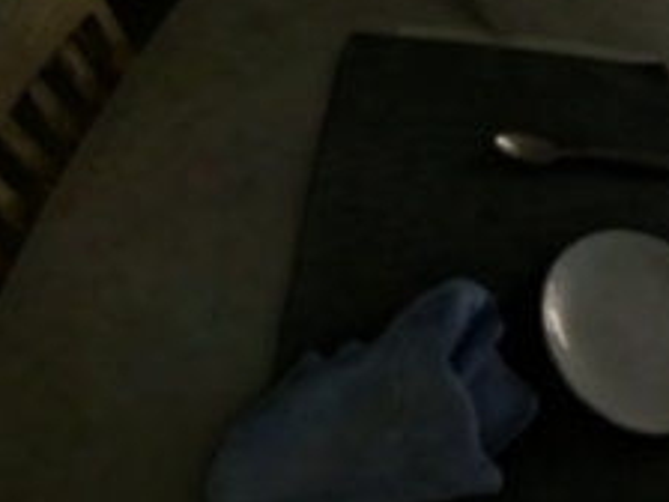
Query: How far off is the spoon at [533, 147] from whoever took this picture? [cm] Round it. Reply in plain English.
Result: Approximately 40cm.
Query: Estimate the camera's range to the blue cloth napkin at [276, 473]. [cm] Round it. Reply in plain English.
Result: Depth: 24cm.
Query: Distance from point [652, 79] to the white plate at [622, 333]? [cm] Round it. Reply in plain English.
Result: Approximately 30cm.
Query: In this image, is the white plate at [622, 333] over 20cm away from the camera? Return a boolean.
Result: True
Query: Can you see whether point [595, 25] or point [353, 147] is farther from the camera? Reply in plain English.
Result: It would be point [595, 25].
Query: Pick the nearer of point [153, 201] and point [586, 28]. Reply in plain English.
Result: That would be point [153, 201].
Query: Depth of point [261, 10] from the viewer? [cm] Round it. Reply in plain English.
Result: Estimated at 55cm.
